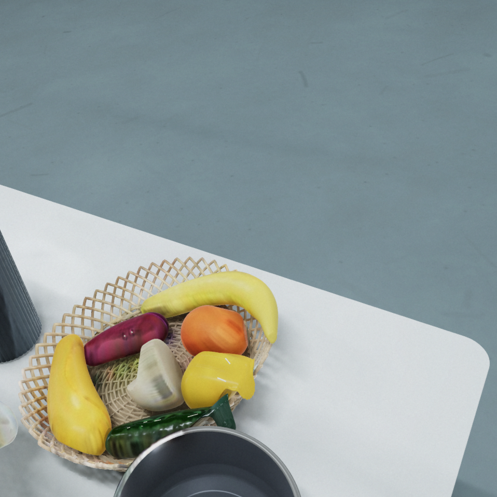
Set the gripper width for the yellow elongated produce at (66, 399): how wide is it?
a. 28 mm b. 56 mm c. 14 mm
b.

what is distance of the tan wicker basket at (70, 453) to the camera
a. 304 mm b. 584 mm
b.

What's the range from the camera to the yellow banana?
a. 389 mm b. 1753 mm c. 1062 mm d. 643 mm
d.

